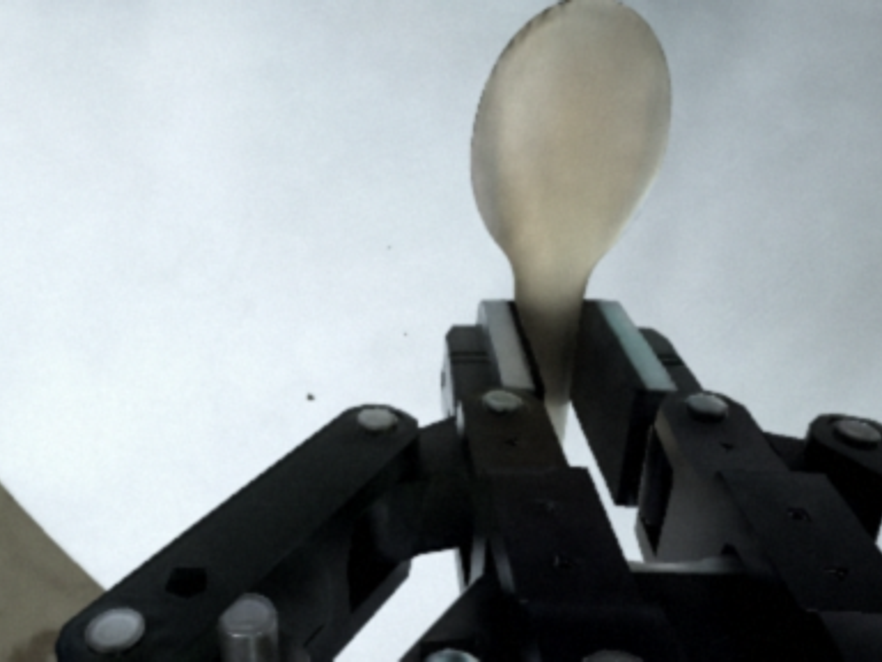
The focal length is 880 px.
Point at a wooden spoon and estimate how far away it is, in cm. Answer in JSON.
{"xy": [573, 65], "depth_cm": 14.5}
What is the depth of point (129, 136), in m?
0.285
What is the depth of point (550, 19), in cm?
14.1
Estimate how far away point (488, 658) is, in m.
0.086
